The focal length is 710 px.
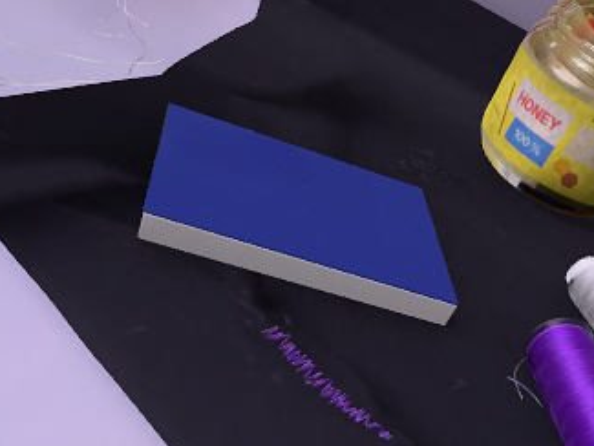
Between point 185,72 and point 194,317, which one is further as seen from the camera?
point 185,72

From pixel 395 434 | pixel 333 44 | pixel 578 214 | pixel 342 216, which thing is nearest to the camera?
pixel 395 434

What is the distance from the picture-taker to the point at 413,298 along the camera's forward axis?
20.1 centimetres

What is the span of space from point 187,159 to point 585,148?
16.2 cm

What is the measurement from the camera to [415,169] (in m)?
0.284

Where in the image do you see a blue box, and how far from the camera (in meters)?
(200, 170), 0.209 meters

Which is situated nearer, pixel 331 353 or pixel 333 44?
pixel 331 353

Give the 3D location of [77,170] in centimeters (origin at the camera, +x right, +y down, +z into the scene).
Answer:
(-6.2, -1.5, 20.5)

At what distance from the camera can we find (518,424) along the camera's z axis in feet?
0.606

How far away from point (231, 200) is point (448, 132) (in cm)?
16.2

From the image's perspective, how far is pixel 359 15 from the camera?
1.366 feet

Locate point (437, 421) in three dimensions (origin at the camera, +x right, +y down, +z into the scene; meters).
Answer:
(0.036, 0.050, 0.175)

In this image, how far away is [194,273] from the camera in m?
0.187

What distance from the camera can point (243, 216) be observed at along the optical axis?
0.652 ft

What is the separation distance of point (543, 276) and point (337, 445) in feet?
0.429

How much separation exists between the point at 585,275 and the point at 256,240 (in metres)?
0.120

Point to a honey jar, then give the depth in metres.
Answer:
[560,99], 0.277 metres

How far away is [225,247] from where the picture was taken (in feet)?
0.626

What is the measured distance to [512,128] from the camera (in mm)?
296
